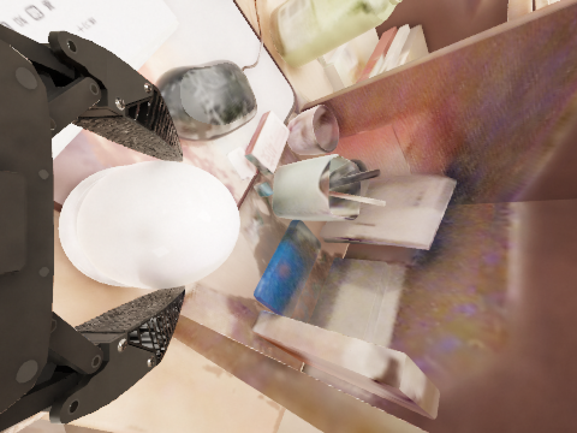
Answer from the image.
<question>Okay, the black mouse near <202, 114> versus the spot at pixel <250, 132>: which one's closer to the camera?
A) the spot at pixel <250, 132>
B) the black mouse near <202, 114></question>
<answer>B) the black mouse near <202, 114></answer>
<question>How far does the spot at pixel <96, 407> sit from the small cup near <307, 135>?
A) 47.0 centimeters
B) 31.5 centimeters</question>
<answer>B) 31.5 centimeters</answer>
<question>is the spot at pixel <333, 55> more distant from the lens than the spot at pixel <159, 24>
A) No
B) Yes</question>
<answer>B) Yes</answer>
